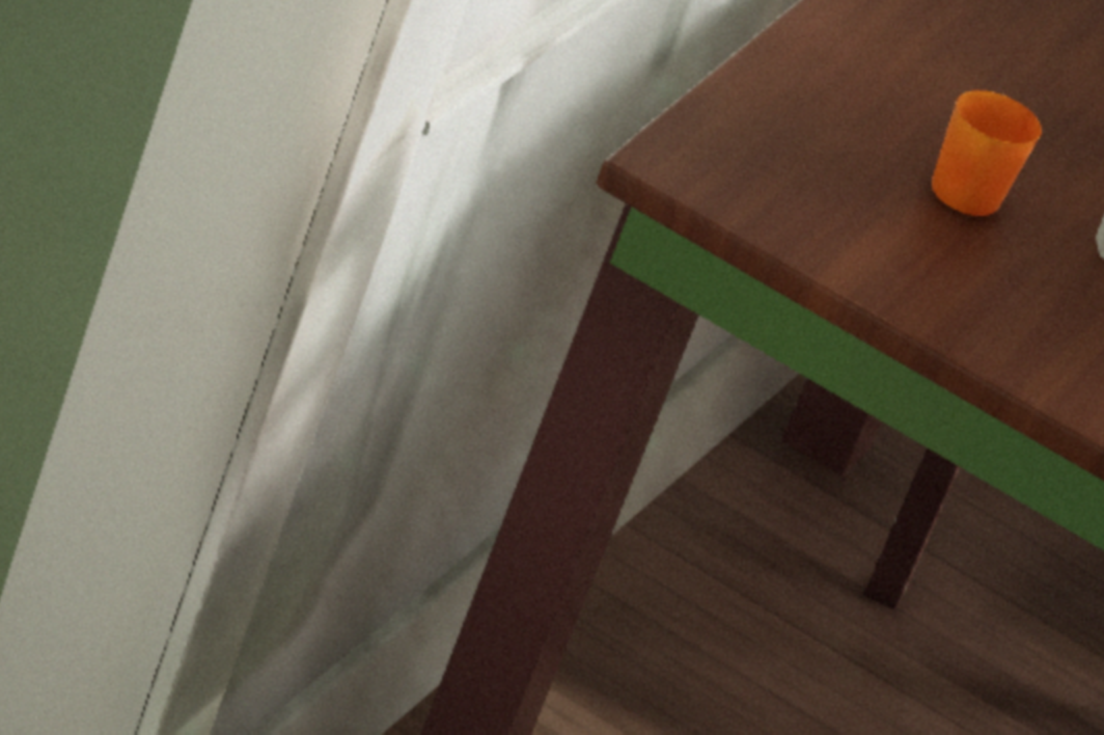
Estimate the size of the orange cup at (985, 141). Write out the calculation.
Physical size ≈ 10.7 cm
Edge pixels: (953, 207), (1008, 97)
Size in pixels = √((1008 − 953)² + (207 − 97)²) = 123 px
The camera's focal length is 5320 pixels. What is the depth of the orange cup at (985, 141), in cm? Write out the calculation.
Depth = focal length × physical size ÷ size in pixels = 5320 × 10.7 ÷ 123 = 462.8 cm
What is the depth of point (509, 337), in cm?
466.0
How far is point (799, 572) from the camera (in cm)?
533.7
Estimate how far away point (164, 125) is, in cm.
408.4
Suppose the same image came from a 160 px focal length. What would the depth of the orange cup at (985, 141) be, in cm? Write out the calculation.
Depth = focal length × physical size ÷ size in pixels = 160 × 10.7 ÷ 123 = 13.9 cm
